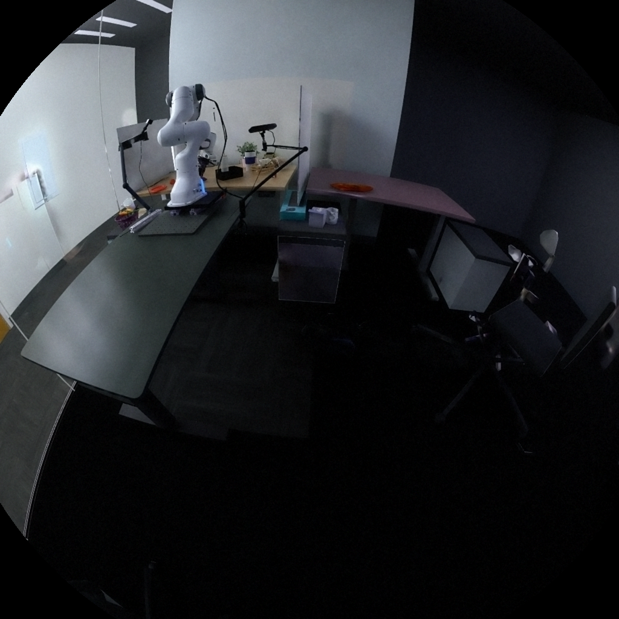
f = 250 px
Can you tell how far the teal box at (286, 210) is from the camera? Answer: About 1.42 meters from the camera.
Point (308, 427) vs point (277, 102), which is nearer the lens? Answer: That would be point (308, 427).
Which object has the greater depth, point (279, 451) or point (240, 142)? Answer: I'd go with point (240, 142).
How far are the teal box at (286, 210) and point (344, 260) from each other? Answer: Approximately 0.86 meters.
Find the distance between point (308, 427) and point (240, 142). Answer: Somewhere around 2.24 meters.
